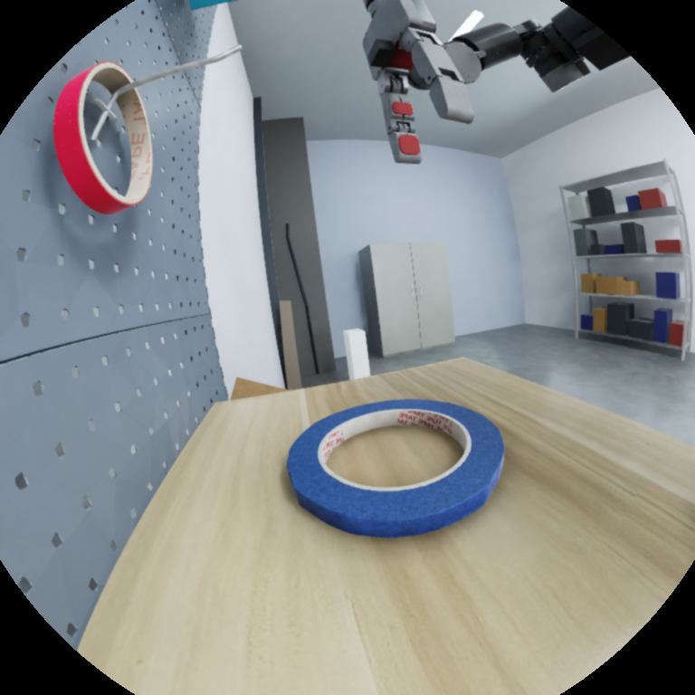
1. Camera distance of the red tape roll @ x=93, y=194? Reply in plain English.
Somewhere near 72 millimetres.
2. Is the blue tape roll @ x=345, y=502 or pixel x=182, y=313 the nearer one? Reply in plain English.
Should be the blue tape roll @ x=345, y=502.
3. Depth ordering question: pixel x=531, y=550 in front of pixel x=365, y=382 relative to the camera? (Y/N)
Y
4. Kindly provide the distance between the blue tape roll @ x=345, y=502 and the red tape roll @ x=93, y=194. Reply in plain English.
170 millimetres
5. How far is pixel x=185, y=263 from where the picture was taken? Reply in plain English.
I'd say 239 millimetres.
